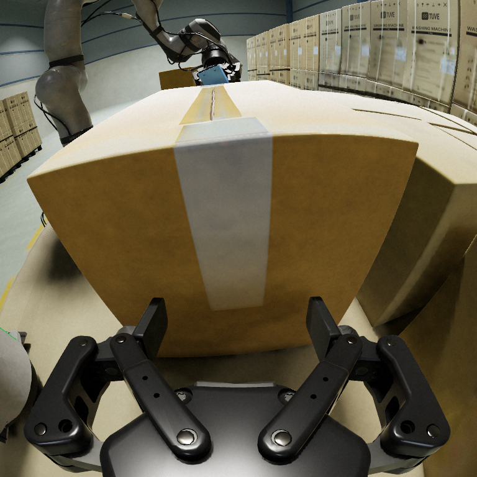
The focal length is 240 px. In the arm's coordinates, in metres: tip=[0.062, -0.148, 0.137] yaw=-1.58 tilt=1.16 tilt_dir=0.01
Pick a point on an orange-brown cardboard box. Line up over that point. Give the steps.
Orange-brown cardboard box: pixel (275, 204)
Going straight down, the gripper lands at: (244, 378)
Error right in the image ~ 0.026 m
Error up in the image ~ 0.033 m
Image right, in the arm's axes = (cos(yaw), sin(yaw)) = (cos(-1.58), sin(-1.58)) = (-0.009, -1.000)
Image up, in the arm's axes = (-sin(yaw), cos(yaw)) = (1.000, -0.009)
Move = error right * image right + error up * image up = 0.026 * (-0.009, -1.000) + 0.033 * (1.000, -0.009) = (0.033, -0.026) m
New position = tip + move = (0.062, -0.148) + (0.033, -0.026) = (0.095, -0.174) m
Distance to move = sqrt(0.033**2 + (-0.026)**2) = 0.042 m
Lined up to begin with (within 0.02 m)? 0.042 >= 0.02, so no
